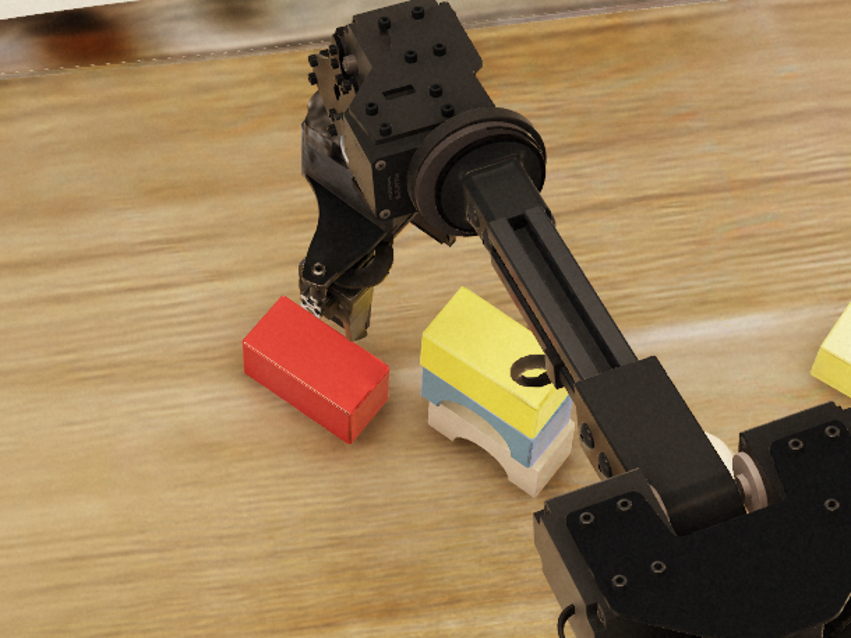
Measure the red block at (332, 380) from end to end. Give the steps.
True span ≈ 6.7 cm
Opposite edges: (254, 326), (377, 411)
Span in the image = sqrt((377 - 254)^2 + (411 - 326)^2) = 150 px
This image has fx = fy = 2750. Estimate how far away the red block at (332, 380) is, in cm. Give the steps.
Depth = focal length * true span / span in the image = 2750 * 6.7 / 150 = 122.8 cm
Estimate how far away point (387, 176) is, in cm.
94.2
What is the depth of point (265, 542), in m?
1.217
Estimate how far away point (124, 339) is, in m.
1.258
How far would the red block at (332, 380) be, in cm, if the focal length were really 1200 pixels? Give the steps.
Depth = focal length * true span / span in the image = 1200 * 6.7 / 150 = 53.6 cm
